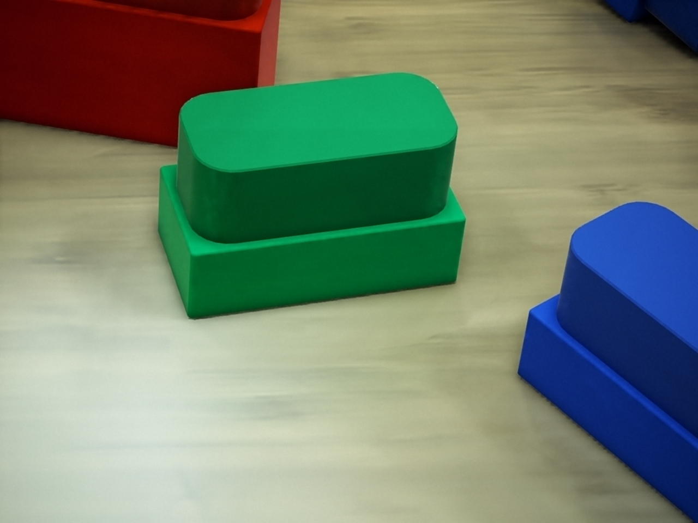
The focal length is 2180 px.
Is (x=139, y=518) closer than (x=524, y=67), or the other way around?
(x=139, y=518)

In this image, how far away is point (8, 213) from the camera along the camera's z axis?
0.505m

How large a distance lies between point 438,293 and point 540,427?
0.149 feet

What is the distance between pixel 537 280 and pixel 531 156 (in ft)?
0.152

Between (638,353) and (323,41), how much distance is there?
15.7cm

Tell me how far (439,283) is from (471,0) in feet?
0.383

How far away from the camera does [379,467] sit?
1.490ft

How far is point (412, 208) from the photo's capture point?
0.482 metres

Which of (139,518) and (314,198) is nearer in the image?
(139,518)

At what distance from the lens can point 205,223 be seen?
1.545 ft

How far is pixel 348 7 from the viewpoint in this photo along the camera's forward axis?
1.898 ft

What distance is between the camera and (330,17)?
1.884 feet

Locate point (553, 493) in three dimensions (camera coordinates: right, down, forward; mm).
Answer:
(42, 48, 453)

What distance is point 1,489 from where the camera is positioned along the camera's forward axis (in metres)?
0.441

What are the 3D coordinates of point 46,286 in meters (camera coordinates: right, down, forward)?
(-0.068, 0.006, 0.487)

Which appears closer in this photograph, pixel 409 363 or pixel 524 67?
pixel 409 363

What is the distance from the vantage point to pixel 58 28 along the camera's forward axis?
1.672 feet
